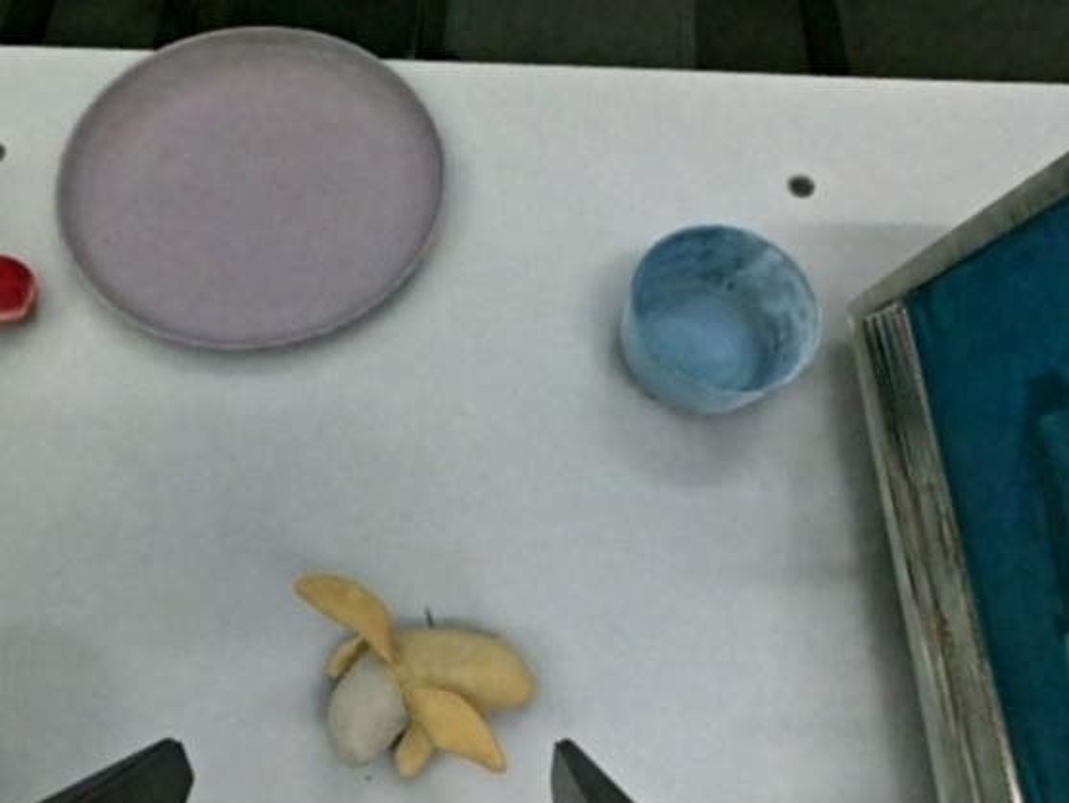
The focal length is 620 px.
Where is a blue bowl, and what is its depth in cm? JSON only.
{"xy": [688, 306], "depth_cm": 42.8}
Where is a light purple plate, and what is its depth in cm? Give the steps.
Pixel: (338, 206)
Edge pixels: (53, 188), (444, 188)
Apparent span = 444 − 53 = 391 px
Real span ≈ 27.1 cm
Depth = focal length × real span / apparent span = 620 × 27.1 / 391 = 43.0 cm
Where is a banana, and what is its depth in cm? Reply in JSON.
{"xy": [438, 669], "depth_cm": 30.7}
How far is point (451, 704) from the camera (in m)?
0.297
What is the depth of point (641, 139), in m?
0.478
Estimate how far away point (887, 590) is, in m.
0.375
